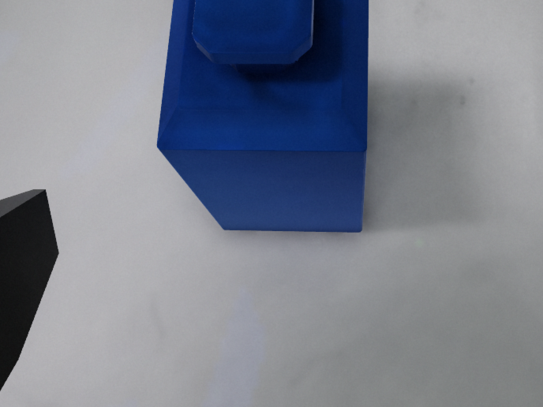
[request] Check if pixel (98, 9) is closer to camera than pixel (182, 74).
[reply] no
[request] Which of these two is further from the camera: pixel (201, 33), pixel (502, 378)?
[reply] Of pixel (201, 33) and pixel (502, 378), the more remote from the camera is pixel (502, 378).
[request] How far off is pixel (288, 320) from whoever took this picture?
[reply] The depth of pixel (288, 320) is 0.190 meters.
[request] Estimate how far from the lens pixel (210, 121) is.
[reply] In camera coordinates, pixel (210, 121) has a depth of 0.130 meters.
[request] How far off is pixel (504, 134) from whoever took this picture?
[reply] From where the picture was taken, pixel (504, 134) is about 0.198 meters away.
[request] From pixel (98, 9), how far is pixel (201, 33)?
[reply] The direct distance between pixel (98, 9) and pixel (201, 33) works out to 0.128 meters.
